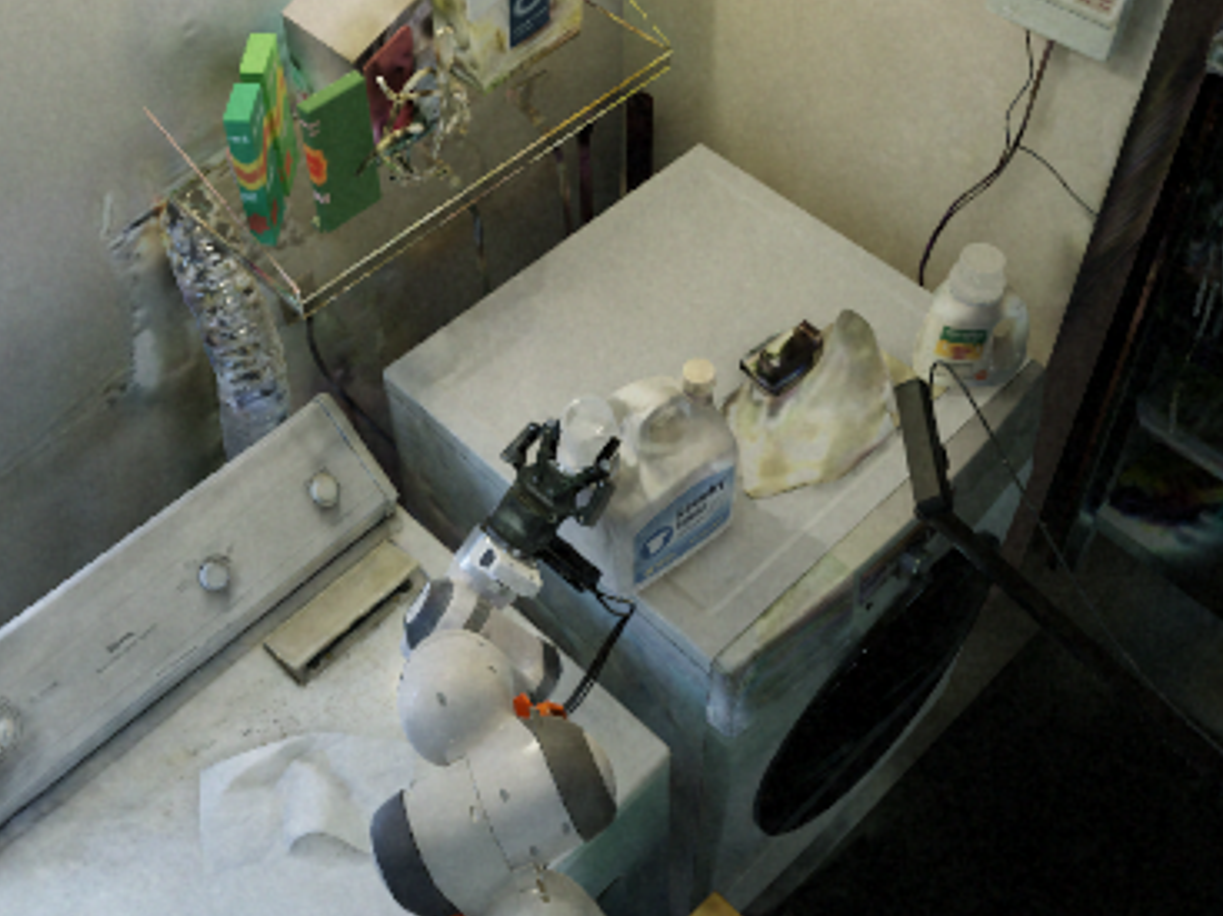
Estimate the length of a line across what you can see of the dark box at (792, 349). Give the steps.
Real size ≈ 11.6 cm
Endpoints: (753, 379), (819, 330)
Size in pixels = √((819 - 753)² + (379 - 330)²) = 82 px
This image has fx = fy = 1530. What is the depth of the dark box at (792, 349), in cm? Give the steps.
Depth = focal length · real size / size in pixels = 1530 · 11.6 / 82 = 216.4 cm
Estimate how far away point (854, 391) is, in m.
2.104
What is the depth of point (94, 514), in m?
2.332
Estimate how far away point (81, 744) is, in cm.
188.1
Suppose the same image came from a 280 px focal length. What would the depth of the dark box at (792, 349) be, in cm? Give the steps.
Depth = focal length · real size / size in pixels = 280 · 11.6 / 82 = 39.6 cm
